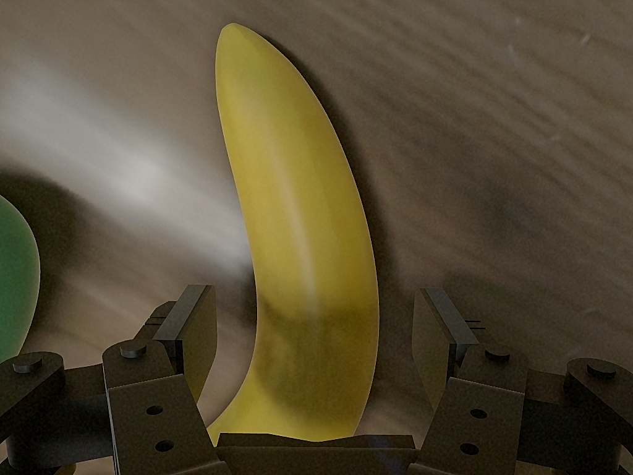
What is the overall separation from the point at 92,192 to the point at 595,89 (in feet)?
0.541

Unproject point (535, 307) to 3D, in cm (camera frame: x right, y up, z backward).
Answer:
(7.4, -2.4, -18.2)

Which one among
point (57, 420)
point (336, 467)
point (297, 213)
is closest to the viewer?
point (336, 467)

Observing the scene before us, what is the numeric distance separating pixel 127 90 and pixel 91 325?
7.8 cm

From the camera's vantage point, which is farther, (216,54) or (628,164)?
(628,164)

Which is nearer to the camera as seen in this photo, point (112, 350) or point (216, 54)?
point (112, 350)

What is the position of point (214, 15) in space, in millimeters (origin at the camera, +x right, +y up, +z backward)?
(-31, 69, -166)

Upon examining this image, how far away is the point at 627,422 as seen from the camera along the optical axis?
0.088m

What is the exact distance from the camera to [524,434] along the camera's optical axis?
0.105 m

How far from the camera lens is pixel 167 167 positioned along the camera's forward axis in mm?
173

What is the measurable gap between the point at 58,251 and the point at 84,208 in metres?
0.017

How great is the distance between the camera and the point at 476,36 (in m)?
0.168

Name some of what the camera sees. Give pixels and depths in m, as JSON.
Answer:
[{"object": "yellow banana", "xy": [284, 195], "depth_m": 0.142}]

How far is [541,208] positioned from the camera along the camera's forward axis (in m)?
0.177

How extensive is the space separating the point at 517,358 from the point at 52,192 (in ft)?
0.483

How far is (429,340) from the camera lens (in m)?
0.134

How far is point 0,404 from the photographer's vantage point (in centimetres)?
9.0

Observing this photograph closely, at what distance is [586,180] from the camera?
0.176 metres
